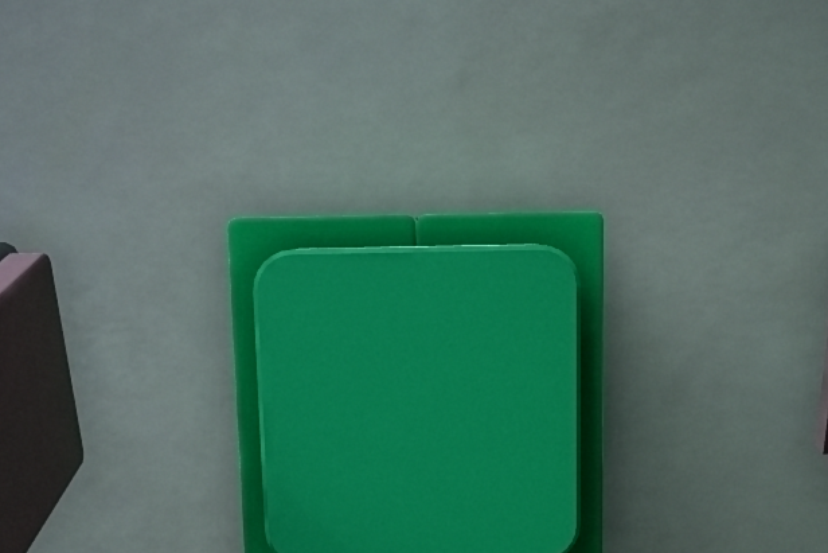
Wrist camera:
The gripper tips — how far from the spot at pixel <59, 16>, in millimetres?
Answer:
62 millimetres.
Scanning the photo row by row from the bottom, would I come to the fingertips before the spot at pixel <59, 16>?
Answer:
Yes.
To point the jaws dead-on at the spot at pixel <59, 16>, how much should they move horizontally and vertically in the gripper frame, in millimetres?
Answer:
Move the gripper 43 millimetres to the left and 23 millimetres up.
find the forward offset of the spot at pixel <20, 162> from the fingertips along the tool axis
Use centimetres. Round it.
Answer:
3 centimetres in the pointing direction.
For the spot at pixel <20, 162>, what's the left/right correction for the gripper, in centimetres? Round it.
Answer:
Maybe 5 centimetres to the left.
